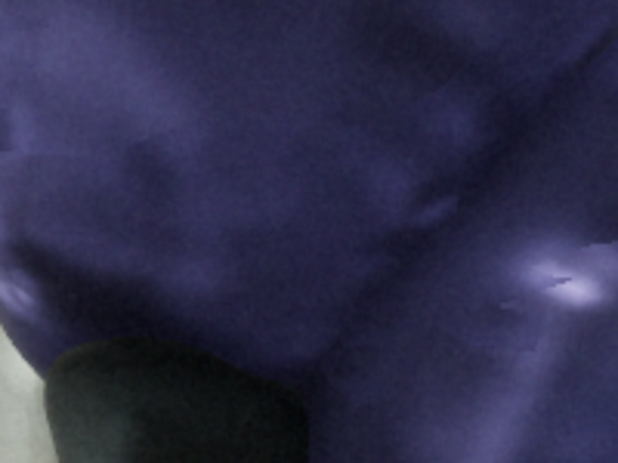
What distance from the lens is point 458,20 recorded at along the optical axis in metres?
0.34

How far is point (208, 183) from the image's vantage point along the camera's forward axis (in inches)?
14.04

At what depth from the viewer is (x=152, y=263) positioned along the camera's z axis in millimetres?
372

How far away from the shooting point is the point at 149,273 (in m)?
0.37

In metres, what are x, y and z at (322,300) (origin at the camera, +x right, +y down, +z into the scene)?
(0.003, 0.015, 0.373)

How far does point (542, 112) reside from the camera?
354mm

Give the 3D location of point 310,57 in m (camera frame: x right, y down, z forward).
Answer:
(0.000, -0.034, 0.345)

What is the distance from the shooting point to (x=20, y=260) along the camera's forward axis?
0.38m

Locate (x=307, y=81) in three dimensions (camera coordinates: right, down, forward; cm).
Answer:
(0.0, -2.9, 34.4)

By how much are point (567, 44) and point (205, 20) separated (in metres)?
0.07

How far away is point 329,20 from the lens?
1.132ft

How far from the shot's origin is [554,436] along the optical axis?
34.5cm

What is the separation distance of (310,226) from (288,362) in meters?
0.04

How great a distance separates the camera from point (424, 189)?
1.155ft
